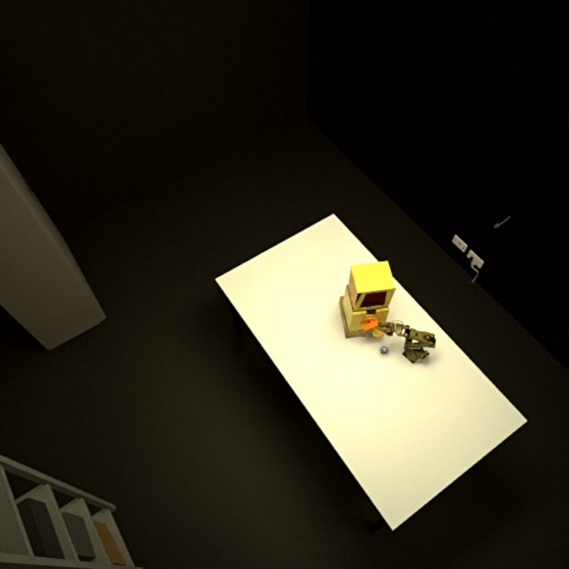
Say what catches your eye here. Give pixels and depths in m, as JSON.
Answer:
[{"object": "yellow vending machine", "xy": [361, 313], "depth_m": 2.523}]

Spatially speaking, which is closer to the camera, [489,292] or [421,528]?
[421,528]

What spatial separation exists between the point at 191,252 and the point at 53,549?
7.910 feet

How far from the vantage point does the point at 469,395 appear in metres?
2.571

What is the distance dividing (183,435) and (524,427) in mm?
2241

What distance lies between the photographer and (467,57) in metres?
2.831

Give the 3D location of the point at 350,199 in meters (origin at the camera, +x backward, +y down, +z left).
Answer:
(-4.254, -0.737, -0.569)

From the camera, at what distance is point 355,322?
260.2cm

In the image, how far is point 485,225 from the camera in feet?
11.171

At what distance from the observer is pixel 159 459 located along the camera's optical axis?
3.152 metres

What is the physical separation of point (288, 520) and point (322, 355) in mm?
1076

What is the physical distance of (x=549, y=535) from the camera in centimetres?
289.3

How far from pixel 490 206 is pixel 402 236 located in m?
0.881

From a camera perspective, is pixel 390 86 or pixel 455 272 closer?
pixel 390 86

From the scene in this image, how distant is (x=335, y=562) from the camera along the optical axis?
2840mm

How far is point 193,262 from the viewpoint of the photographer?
3.940 m

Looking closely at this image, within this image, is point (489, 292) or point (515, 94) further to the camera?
point (489, 292)

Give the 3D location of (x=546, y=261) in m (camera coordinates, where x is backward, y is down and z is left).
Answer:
(-3.090, -0.148, -1.653)
